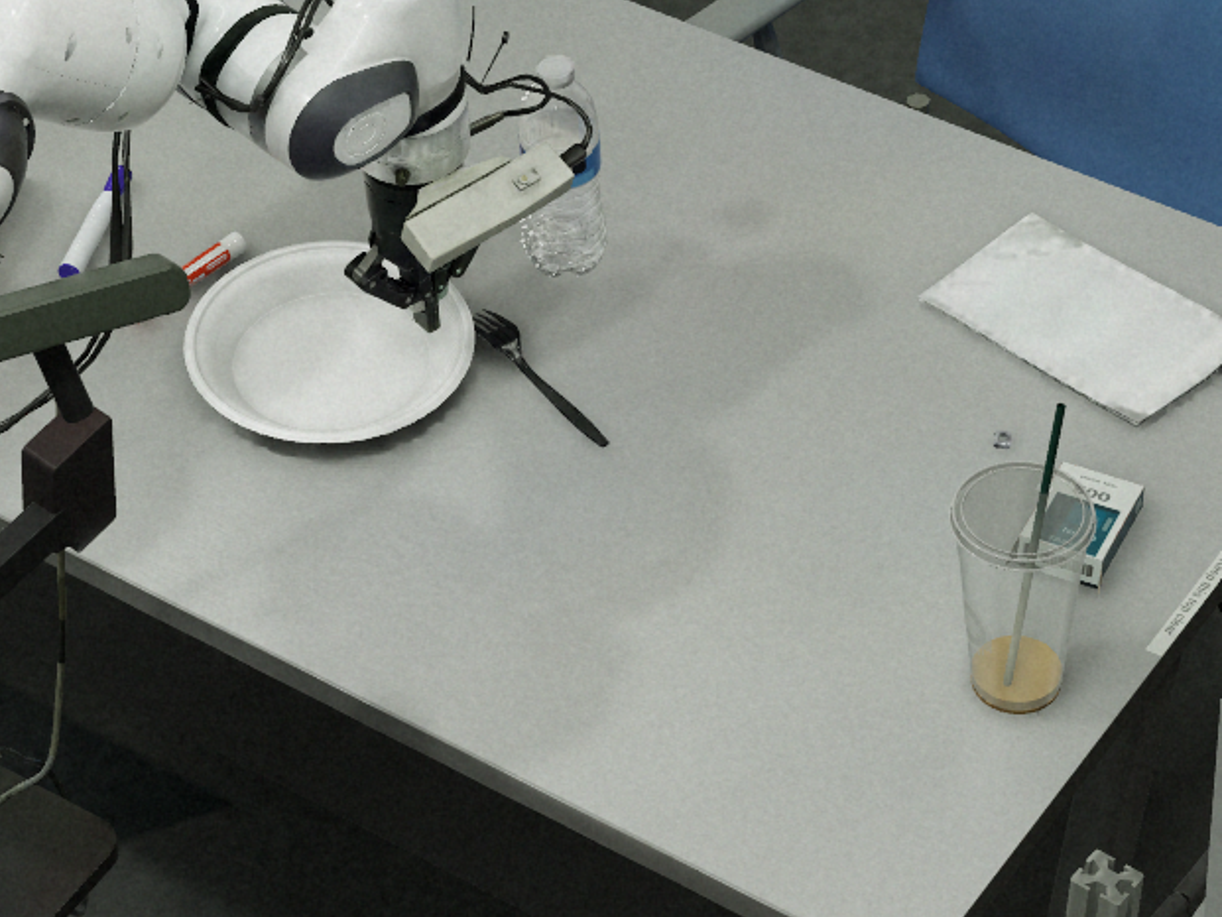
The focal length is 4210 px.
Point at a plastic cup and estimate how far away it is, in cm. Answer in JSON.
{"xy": [1022, 664], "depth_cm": 290.3}
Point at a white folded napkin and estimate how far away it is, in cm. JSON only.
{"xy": [1073, 339], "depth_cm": 321.3}
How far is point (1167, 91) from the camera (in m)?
3.565
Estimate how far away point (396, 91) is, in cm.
298.7
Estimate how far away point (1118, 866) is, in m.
3.211
